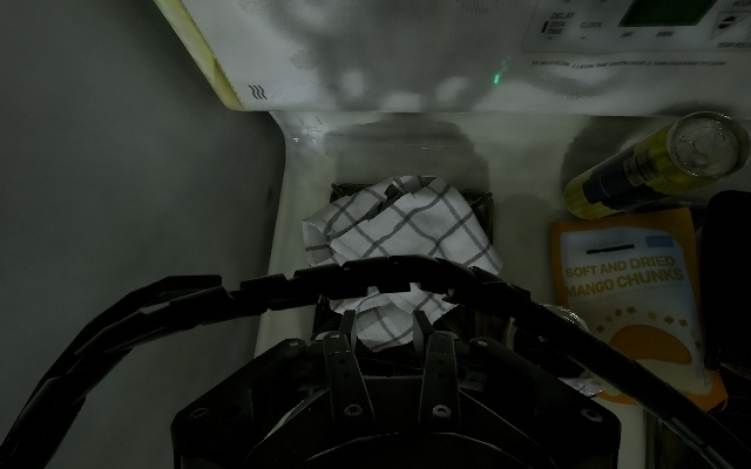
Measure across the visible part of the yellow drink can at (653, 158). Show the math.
True span ≈ 5.6 cm
Edge pixels: (646, 137), (666, 197)
Span in pixels = sqrt((666 - 646)^2 + (197 - 137)^2) = 63 px
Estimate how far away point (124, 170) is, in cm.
20.6
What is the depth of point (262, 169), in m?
0.390
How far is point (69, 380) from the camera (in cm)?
5.7
